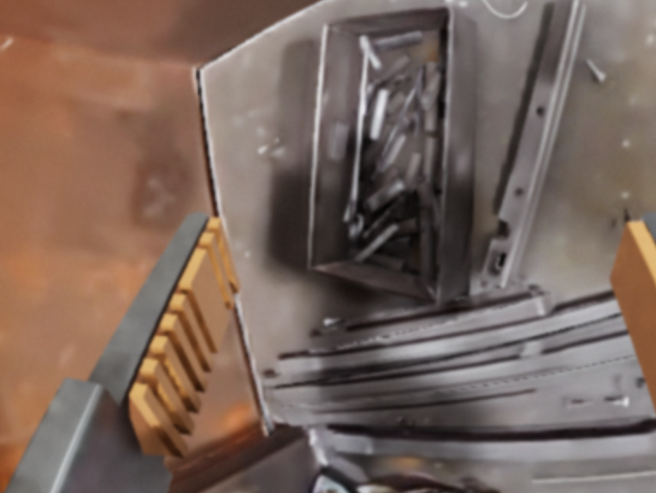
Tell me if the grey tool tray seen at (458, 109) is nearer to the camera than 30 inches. Yes
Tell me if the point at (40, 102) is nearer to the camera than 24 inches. Yes
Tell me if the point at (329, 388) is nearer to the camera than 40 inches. Yes
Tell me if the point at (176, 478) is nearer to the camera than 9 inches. No
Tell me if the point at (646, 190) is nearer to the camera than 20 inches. Yes
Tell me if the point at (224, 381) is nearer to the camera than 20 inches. Yes
